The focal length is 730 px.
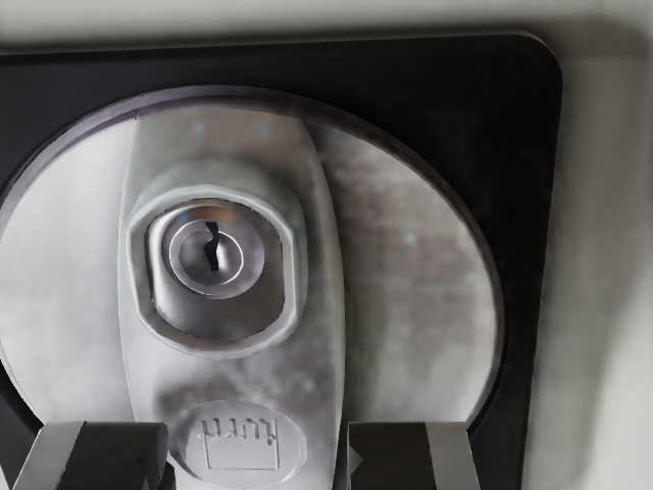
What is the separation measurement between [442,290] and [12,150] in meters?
0.060

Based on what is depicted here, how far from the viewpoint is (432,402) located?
0.367ft

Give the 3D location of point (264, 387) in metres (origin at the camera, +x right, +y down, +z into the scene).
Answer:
(-0.008, 0.018, 0.093)

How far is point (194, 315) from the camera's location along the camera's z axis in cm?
8.8

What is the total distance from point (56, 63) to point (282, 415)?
0.176 ft

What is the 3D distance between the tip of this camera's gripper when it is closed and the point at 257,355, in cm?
1.5

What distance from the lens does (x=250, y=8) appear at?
8.8 centimetres

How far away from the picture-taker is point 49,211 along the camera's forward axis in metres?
0.097

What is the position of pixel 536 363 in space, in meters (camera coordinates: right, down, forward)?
(0.032, 0.018, 0.111)

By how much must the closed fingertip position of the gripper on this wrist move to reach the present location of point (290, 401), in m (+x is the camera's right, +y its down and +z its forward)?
(0.004, -0.007, -0.003)

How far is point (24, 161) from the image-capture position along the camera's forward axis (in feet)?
0.312

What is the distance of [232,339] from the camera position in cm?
9.0

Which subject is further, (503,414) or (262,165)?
(503,414)

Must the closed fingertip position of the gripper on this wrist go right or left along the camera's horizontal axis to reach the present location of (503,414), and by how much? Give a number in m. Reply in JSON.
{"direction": "right", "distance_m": 0.036}

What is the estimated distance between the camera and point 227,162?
0.277 feet

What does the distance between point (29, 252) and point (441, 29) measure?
0.063m

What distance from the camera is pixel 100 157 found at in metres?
0.093

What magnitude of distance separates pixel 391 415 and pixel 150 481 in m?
0.041

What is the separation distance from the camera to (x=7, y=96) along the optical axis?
9.0 centimetres

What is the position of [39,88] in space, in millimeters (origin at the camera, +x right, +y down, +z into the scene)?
(-35, -19, 89)
